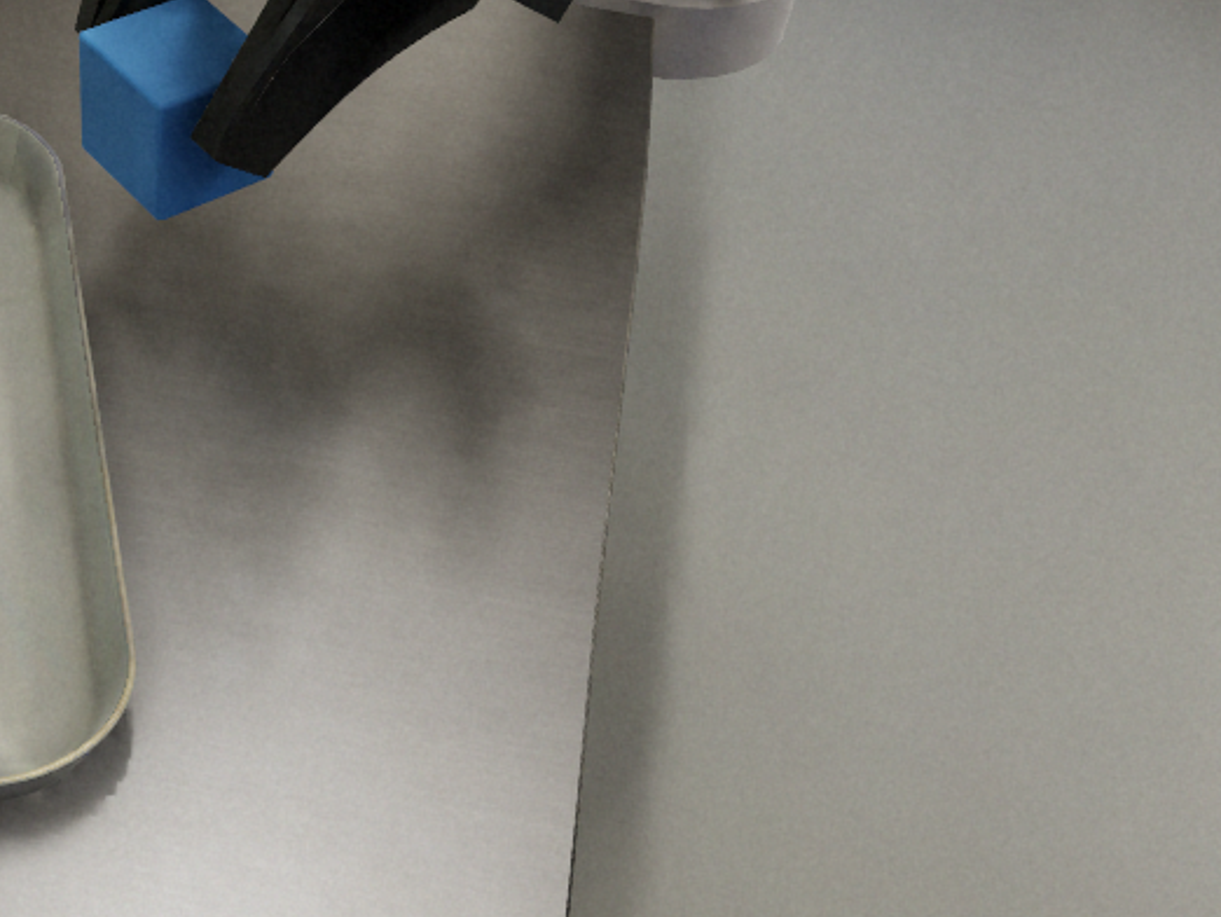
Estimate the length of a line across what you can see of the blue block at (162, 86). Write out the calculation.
Actual span ≈ 5.0 cm
Edge pixels: (137, 12), (203, 203)
Apparent span = √((203 − 137)² + (203 − 12)²) = 202 px
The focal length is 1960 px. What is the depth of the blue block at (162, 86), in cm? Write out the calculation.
Depth = focal length × actual span / apparent span = 1960 × 5.0 / 202 = 48.5 cm
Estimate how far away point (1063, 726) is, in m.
1.567
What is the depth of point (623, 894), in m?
1.417
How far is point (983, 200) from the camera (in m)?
2.031
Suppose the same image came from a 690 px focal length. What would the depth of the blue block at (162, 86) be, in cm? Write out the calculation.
Depth = focal length × actual span / apparent span = 690 × 5.0 / 202 = 17.1 cm
